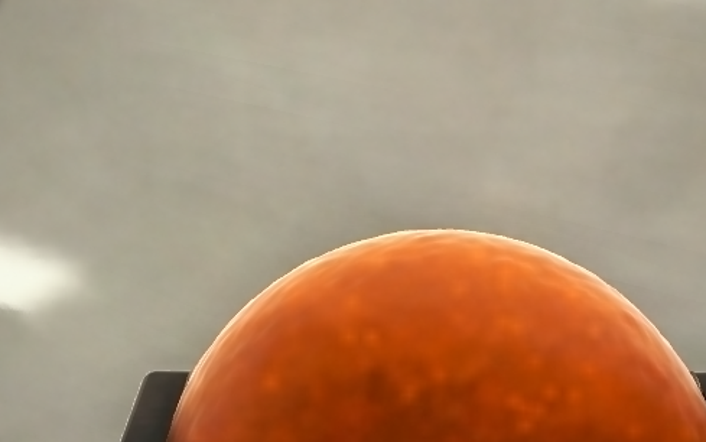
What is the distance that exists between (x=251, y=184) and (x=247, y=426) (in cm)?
7.2

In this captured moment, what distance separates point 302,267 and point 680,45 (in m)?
0.07

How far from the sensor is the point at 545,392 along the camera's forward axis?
124 millimetres

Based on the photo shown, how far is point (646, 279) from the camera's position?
20.1 centimetres

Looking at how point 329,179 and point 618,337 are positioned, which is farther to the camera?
point 329,179

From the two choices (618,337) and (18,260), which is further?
(18,260)

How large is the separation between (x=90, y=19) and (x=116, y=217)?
0.109 ft

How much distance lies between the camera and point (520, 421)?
0.400 ft

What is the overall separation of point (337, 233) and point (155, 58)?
4.1cm

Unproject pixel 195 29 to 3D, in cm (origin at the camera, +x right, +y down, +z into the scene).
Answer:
(-2.4, -2.9, 18.4)

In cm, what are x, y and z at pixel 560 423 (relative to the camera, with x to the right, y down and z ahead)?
(2.2, 2.1, 12.3)

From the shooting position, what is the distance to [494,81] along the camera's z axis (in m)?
0.19

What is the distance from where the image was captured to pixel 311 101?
18.9cm

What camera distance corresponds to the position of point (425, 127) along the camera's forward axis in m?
0.19

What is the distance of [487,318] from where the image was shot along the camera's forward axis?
13.0cm

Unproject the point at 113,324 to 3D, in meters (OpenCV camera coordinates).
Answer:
(-0.041, 0.018, 0.206)

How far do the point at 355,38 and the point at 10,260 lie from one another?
0.07 meters

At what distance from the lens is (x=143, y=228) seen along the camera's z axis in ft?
0.65

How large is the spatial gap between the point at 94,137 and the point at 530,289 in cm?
8.6

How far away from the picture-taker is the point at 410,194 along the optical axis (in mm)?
195
